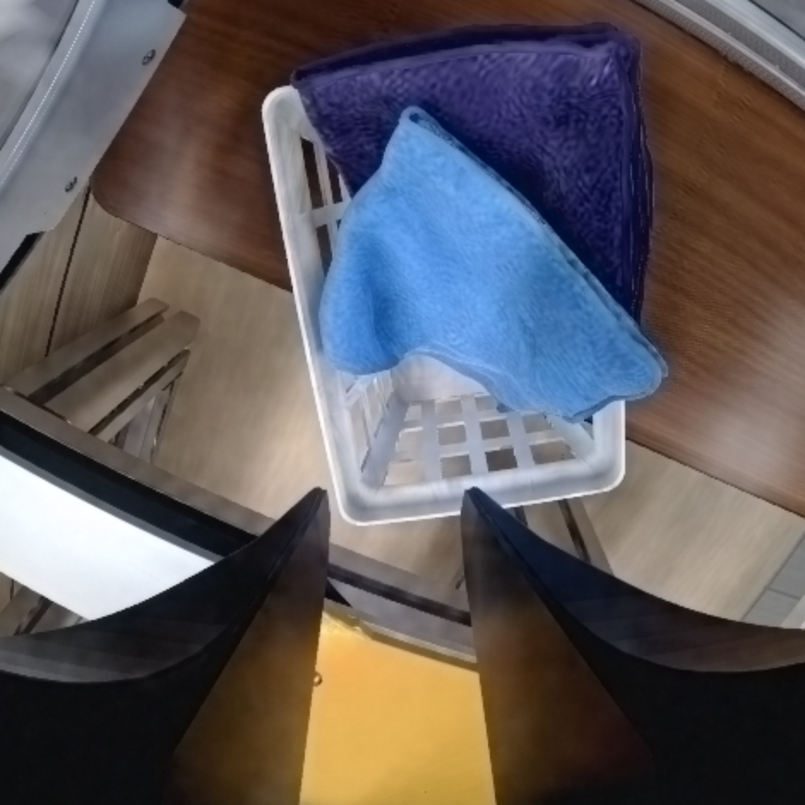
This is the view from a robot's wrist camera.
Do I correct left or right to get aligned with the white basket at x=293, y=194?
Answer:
left
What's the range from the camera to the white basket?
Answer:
around 192 millimetres
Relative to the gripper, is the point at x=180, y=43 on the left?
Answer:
yes
